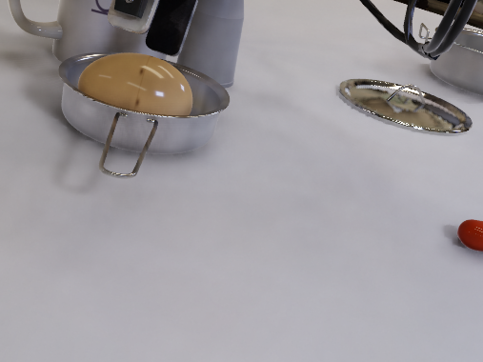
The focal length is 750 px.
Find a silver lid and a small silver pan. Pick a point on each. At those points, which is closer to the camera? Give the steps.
Silver lid: at (372, 96), depth ≈ 57.2 cm
Small silver pan: at (163, 138), depth ≈ 39.8 cm
Depths: 39.8 < 57.2
Closer to the camera: small silver pan
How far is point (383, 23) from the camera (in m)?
0.470
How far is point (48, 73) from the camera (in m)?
0.492
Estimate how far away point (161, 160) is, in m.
0.401
